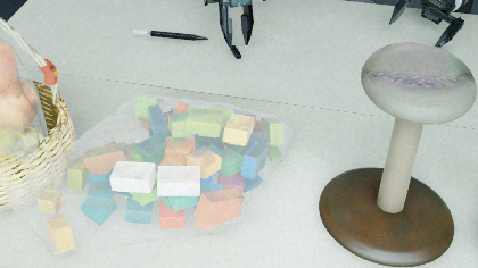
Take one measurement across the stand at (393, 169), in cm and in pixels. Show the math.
Real span ≈ 26.1 cm
Endpoints: (378, 264), (414, 42)
Span in the image = √((414 − 378)² + (264 − 42)²) = 225 px
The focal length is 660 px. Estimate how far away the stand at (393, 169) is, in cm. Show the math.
Depth = focal length × real span ÷ span in the image = 660 × 26.1 ÷ 225 = 76.6 cm
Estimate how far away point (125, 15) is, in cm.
128.4
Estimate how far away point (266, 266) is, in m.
0.771
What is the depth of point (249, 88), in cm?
108.2
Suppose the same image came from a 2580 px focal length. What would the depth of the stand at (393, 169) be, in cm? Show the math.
Depth = focal length × real span ÷ span in the image = 2580 × 26.1 ÷ 225 = 299.3 cm
